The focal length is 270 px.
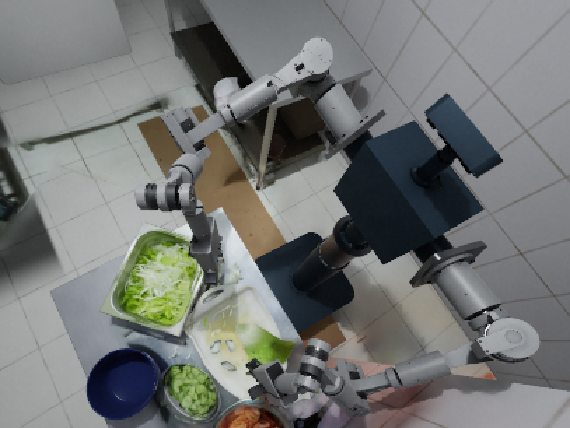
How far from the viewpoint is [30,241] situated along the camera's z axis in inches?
66.92

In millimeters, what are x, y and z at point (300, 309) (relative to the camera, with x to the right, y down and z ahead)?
(88, 616, 1586)

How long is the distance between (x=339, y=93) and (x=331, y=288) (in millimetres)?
1221

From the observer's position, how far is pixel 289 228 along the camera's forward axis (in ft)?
6.866

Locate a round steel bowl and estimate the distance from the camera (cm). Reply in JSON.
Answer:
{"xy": [221, 421], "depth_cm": 71.7}

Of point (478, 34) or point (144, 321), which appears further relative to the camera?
point (478, 34)

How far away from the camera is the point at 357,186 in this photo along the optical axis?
76.8 cm

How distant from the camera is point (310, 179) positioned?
2329 mm

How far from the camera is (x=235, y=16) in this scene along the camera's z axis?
66.77 inches

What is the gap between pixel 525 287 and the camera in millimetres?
1516

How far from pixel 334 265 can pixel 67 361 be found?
5.541 ft

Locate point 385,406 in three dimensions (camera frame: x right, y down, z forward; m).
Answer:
(0.320, 0.625, 0.782)

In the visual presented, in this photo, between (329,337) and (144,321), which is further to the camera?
(329,337)

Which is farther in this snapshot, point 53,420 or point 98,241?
point 98,241

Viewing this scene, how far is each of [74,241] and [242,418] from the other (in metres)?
1.711

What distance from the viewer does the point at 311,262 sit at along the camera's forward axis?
1.256 metres

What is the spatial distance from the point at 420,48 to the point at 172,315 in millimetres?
1769

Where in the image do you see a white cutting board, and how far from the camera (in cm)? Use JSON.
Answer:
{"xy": [263, 318], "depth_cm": 92.3}

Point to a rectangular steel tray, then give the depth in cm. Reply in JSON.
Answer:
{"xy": [153, 235], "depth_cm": 92.3}

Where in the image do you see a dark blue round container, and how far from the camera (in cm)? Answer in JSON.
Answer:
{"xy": [108, 385], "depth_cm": 73.5}

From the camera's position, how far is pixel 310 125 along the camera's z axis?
7.030 feet
